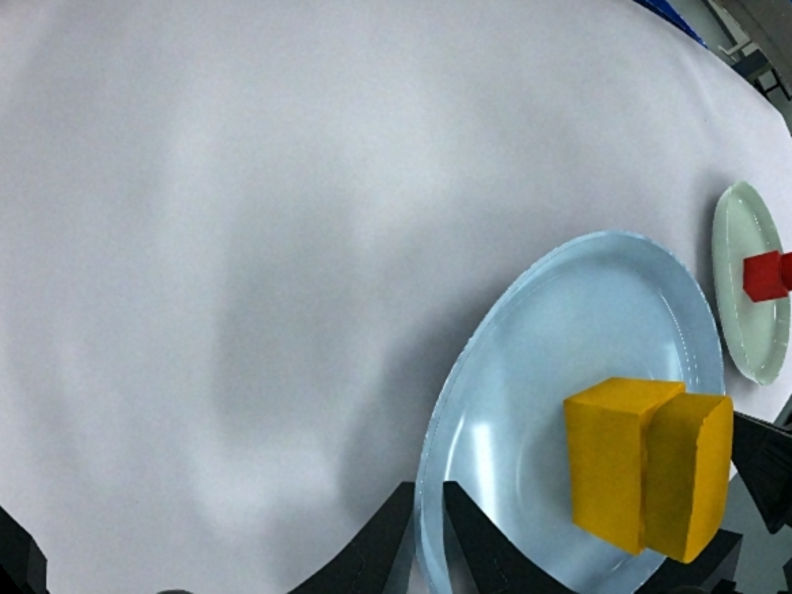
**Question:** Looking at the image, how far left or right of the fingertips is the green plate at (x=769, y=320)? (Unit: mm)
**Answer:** About 340 millimetres right, I think.

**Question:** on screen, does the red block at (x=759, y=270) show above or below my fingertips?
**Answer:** In the picture, the red block at (x=759, y=270) is above the fingertips.

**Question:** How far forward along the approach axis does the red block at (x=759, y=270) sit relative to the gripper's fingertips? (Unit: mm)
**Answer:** 116 millimetres or so.

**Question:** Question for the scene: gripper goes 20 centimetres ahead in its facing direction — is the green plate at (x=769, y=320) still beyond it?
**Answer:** No.

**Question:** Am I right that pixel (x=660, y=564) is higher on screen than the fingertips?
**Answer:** No.

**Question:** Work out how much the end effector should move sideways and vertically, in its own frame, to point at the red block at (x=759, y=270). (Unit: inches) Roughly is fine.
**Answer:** Move 11 inches right and 2 inches up.

